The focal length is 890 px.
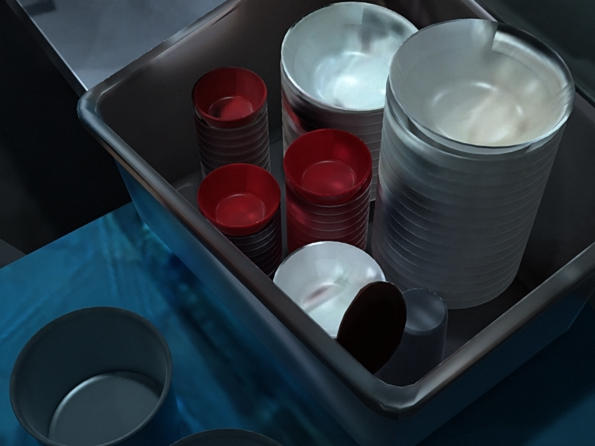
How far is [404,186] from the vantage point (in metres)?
0.79

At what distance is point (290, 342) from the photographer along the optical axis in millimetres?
818

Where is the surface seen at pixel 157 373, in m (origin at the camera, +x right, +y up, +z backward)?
(-0.137, -0.147, -0.874)

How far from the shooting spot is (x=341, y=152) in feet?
2.92

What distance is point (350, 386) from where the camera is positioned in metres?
0.69

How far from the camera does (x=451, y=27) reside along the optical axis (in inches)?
31.35

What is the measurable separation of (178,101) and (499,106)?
1.172ft

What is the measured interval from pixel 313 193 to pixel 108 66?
21.03 inches

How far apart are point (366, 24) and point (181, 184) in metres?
0.28

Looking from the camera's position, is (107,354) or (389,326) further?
(107,354)

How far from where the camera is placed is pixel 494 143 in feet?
2.51

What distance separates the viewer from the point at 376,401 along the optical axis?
67.5 cm

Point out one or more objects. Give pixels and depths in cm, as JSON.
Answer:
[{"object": "red cups", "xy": [237, 189], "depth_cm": 91.7}, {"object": "dark brown disc", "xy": [378, 306], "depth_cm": 70.9}, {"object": "red cup", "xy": [243, 88], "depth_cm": 93.4}, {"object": "white bowl", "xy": [474, 100], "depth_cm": 79.8}]

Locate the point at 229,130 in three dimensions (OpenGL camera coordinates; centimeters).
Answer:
(-6.8, 9.3, -89.2)

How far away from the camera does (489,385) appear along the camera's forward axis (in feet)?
2.84

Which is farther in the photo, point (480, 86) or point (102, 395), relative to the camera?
point (102, 395)

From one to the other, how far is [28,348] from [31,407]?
0.191 feet

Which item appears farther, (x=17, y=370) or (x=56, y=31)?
(x=56, y=31)
